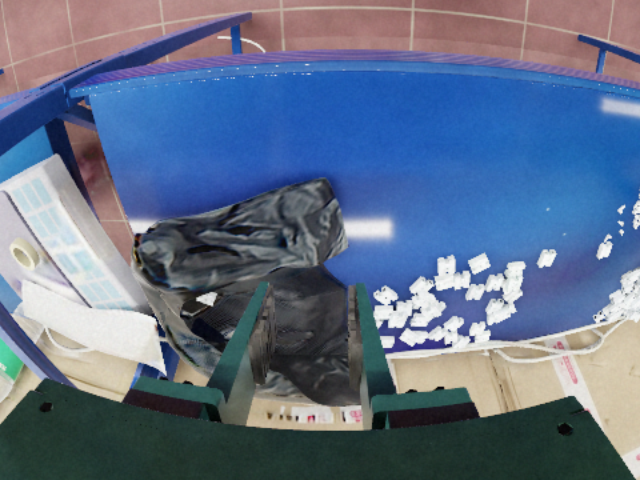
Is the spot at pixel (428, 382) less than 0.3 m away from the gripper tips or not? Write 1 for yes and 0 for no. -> 0
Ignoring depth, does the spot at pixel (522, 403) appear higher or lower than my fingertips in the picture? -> Lower
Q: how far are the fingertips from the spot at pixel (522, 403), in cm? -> 44.5 cm
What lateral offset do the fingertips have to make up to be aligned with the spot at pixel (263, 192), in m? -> Left 0.053 m
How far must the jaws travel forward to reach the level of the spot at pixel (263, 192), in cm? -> 15.5 cm
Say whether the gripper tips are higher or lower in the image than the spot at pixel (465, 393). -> Higher
